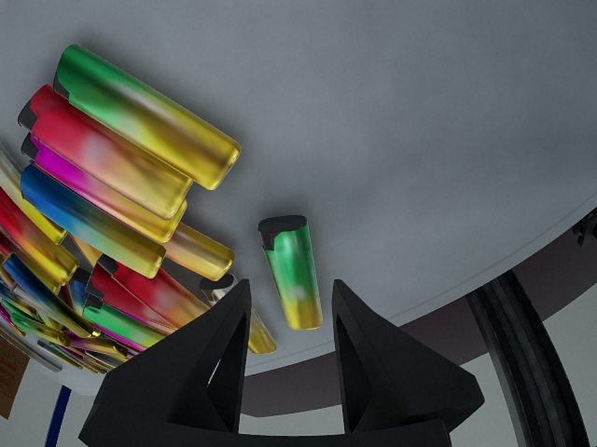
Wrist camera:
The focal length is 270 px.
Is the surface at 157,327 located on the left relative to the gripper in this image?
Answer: yep
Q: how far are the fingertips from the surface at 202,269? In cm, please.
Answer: 4.3 cm
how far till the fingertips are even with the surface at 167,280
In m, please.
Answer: 0.010 m
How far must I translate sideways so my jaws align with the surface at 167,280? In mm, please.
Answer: left 64 mm
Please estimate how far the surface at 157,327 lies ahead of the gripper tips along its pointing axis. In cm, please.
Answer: 1.0 cm
